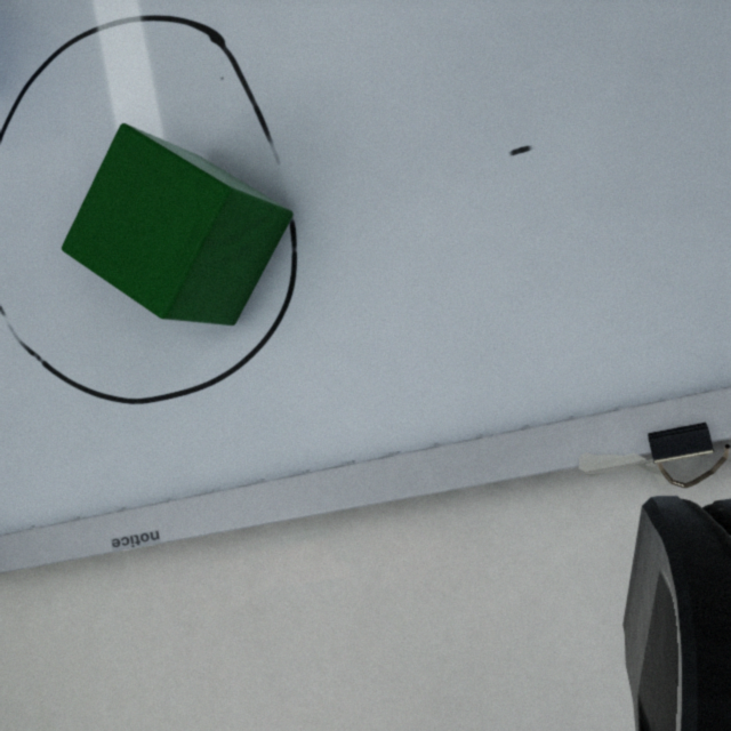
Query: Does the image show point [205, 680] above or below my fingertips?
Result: below
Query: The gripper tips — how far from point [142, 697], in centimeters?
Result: about 29.9 cm
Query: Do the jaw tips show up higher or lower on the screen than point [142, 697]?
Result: higher
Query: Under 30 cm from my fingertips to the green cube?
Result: yes
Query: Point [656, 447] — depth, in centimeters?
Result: about 27.0 cm
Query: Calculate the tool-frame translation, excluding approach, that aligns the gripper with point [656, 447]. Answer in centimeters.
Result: 4.9 cm right, 6.7 cm down
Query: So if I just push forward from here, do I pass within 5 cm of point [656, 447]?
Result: no
